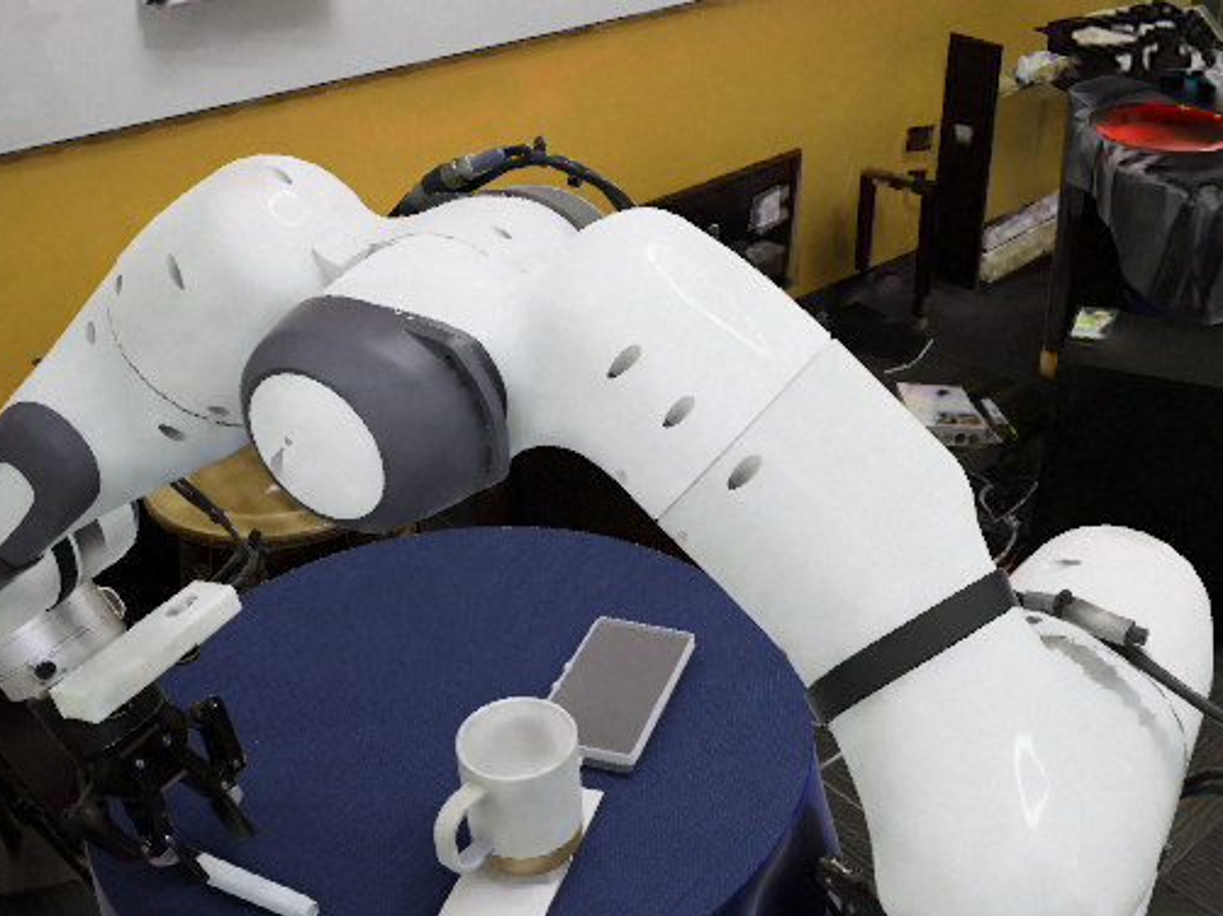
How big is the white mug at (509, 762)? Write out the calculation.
Actual size ≈ 12.9 cm
Opposite edges: (509, 699), (509, 874)
Apparent size = 874 − 699 = 175 px
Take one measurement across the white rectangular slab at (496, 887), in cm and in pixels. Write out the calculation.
Actual size ≈ 7.6 cm
Opposite edges: (458, 879), (552, 900)
Apparent size = √((552 − 458)² + (900 − 879)²) = 96 px
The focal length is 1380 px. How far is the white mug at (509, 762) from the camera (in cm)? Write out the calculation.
Distance = focal length × actual size ÷ apparent size = 1380 × 12.9 ÷ 175 = 101.7 cm
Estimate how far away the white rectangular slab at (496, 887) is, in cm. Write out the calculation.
Distance = focal length × actual size ÷ apparent size = 1380 × 7.6 ÷ 96 = 109.2 cm
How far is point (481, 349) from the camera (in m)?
0.560
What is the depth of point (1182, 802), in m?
2.152
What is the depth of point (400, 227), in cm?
64.3
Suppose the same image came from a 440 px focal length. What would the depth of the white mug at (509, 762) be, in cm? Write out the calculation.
Distance = focal length × actual size ÷ apparent size = 440 × 12.9 ÷ 175 = 32.4 cm
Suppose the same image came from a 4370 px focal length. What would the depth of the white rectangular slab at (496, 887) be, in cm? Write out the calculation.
Distance = focal length × actual size ÷ apparent size = 4370 × 7.6 ÷ 96 = 346.0 cm
